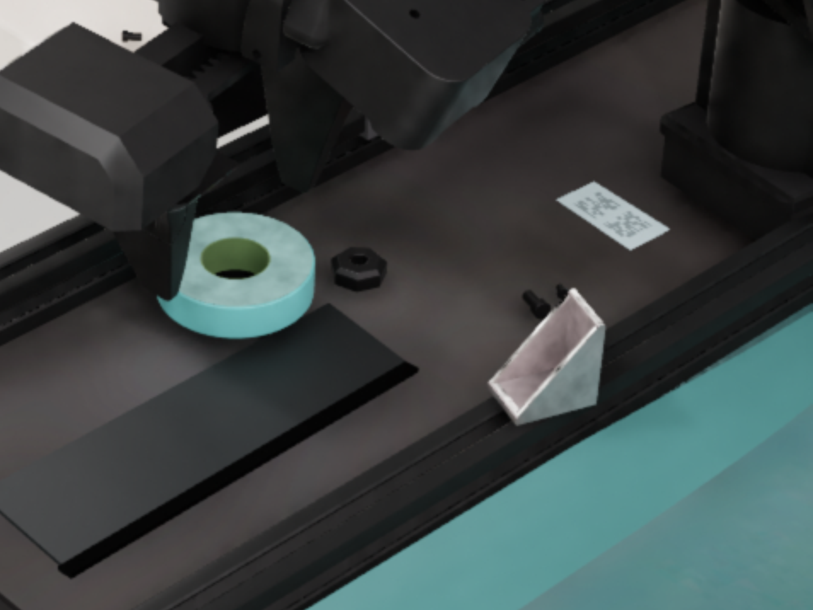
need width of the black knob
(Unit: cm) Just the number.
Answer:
1.8
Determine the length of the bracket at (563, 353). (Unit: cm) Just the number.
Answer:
3.9
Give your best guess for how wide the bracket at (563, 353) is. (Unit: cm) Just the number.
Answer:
2.8
